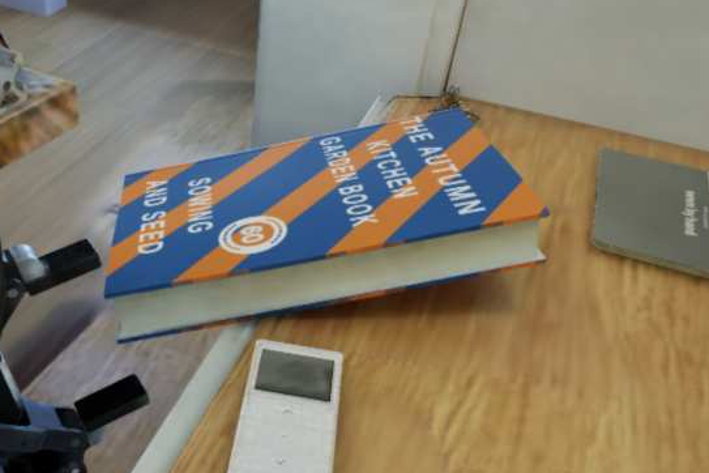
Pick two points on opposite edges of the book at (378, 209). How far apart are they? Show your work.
True span ≈ 23.1 cm
Edges: (108, 262), (524, 181)
Apparent span = √((524 - 108)² + (262 - 181)²) = 424 px
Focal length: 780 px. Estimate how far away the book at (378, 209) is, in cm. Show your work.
Distance = focal length × true span / apparent span = 780 × 23.1 / 424 = 42.5 cm
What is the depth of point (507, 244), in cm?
41.1
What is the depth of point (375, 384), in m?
0.387
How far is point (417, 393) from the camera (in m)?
0.384
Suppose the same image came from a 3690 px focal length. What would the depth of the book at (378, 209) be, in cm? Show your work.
Distance = focal length × true span / apparent span = 3690 × 23.1 / 424 = 201.0 cm
